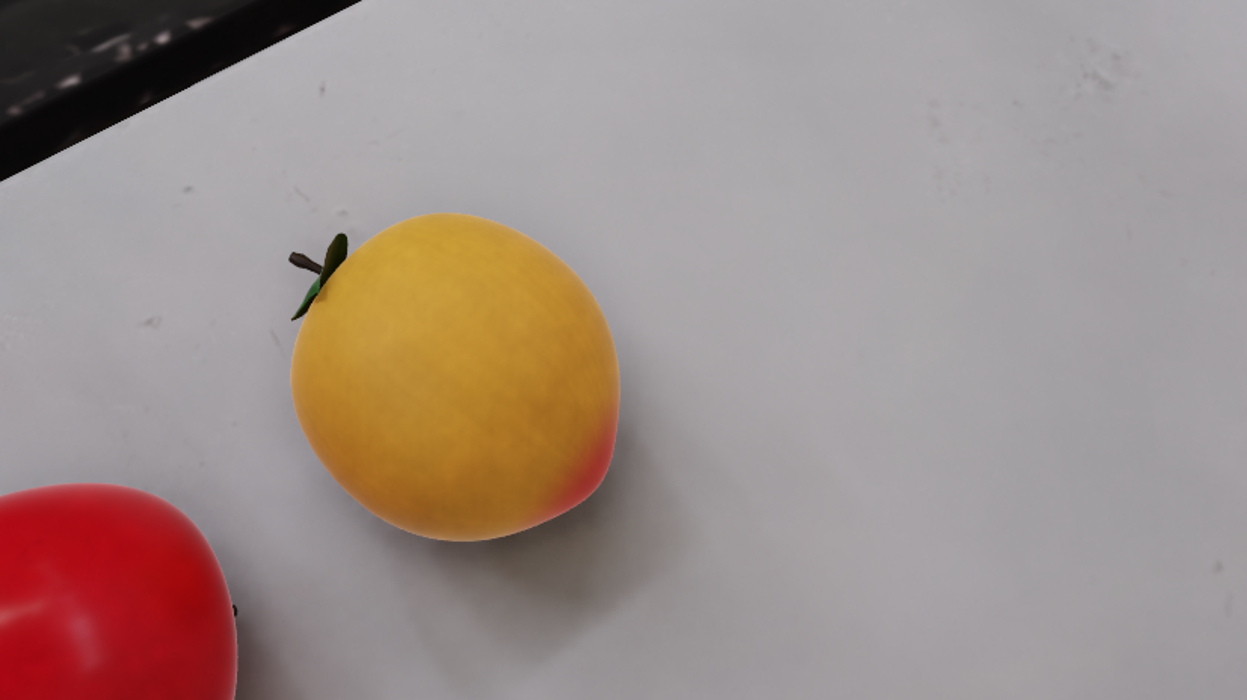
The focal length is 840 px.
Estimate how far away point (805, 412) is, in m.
0.239
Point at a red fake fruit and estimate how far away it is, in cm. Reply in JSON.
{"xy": [68, 599], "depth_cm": 15.5}
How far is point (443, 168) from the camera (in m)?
0.271
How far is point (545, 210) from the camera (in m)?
0.264
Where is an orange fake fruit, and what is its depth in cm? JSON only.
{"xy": [467, 444], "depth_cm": 16.9}
